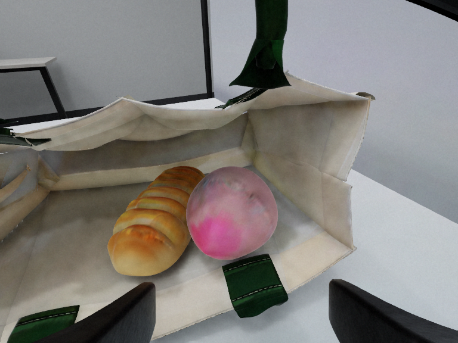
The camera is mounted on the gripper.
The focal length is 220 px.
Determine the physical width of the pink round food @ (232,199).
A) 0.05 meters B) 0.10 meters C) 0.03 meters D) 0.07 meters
D
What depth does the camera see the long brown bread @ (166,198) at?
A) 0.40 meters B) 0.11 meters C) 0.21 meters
C
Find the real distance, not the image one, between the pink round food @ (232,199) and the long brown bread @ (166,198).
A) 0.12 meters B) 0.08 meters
B
